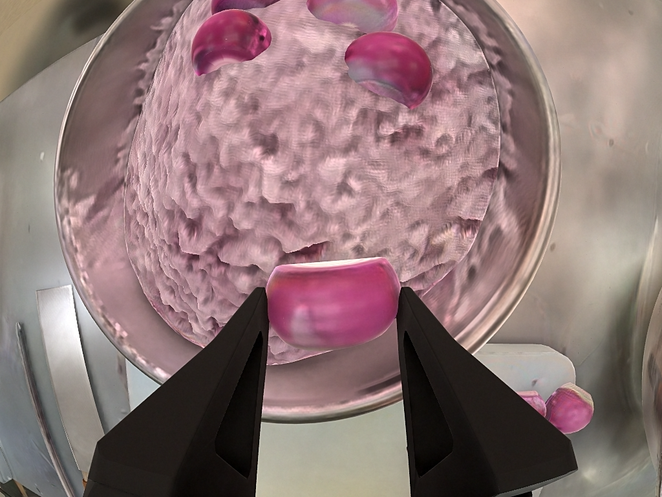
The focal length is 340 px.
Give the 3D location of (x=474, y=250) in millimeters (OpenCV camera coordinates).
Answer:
(84, 1, 184)

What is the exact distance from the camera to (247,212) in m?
0.142

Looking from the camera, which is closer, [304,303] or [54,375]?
[304,303]

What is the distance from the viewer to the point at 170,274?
0.553 ft

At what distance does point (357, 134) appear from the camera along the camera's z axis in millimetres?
145

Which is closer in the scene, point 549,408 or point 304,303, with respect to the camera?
point 304,303

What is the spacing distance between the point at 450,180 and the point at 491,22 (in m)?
0.102

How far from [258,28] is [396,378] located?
0.595ft

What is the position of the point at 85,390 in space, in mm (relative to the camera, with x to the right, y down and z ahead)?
(-283, 163, 290)

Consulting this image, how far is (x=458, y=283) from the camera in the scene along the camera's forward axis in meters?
0.181

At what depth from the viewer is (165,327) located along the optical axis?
197 mm

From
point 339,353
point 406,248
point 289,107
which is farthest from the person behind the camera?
point 339,353

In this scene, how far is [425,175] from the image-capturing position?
0.160 meters

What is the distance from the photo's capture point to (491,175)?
0.180 meters

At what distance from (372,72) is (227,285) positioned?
0.121m

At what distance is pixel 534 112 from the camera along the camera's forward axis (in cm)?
14.8

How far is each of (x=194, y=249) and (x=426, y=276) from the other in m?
0.122
